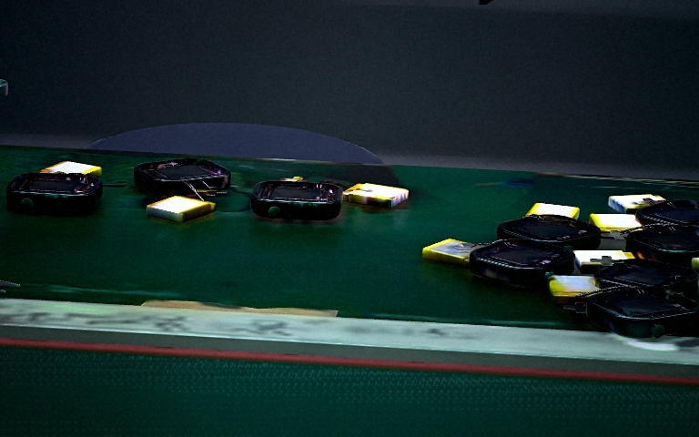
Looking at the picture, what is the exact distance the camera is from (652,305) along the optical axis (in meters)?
1.134

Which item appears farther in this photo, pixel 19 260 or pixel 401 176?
pixel 401 176

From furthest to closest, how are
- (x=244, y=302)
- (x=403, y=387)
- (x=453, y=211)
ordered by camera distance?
(x=453, y=211) > (x=244, y=302) > (x=403, y=387)

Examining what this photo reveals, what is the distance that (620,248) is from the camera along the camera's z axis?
1.257 m

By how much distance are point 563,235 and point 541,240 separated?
21 millimetres

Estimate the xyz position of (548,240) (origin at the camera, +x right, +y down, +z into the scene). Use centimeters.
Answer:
(9.7, 1.1, 122.8)

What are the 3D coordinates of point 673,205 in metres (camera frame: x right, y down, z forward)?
(0.168, -0.007, 1.306)

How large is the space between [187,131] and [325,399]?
4.395 ft

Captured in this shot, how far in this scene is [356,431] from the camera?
1.006 metres

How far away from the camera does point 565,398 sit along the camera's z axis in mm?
1053

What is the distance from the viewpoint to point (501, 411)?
1.034 metres

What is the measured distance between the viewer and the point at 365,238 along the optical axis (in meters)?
1.257

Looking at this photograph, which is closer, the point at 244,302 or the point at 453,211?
the point at 244,302

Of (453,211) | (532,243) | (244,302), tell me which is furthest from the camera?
(453,211)

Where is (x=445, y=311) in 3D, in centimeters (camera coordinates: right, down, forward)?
(4.4, 4.3, 114.8)

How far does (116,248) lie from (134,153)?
18.6 centimetres

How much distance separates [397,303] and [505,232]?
0.349 feet

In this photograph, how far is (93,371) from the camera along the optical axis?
1063 mm

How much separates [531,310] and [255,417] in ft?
0.612

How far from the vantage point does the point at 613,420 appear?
1030 millimetres

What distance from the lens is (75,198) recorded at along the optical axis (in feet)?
4.187

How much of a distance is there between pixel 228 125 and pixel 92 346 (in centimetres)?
130.7

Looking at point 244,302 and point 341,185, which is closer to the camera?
point 244,302
